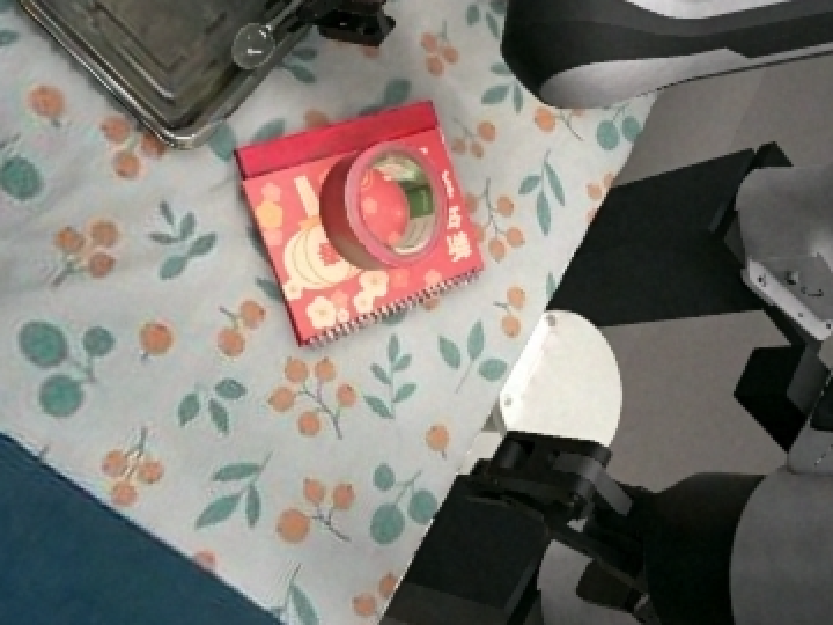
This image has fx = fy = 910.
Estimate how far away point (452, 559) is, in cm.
95.5
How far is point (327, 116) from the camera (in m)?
0.812
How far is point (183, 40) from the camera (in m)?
0.750
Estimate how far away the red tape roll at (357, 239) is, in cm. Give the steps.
Physical span ≈ 10.8 cm
Edge pixels: (384, 141), (384, 270)
Apparent span = 270 − 141 = 129 px
Depth = focal length × physical span ÷ apparent span = 910 × 10.8 ÷ 129 = 76.2 cm
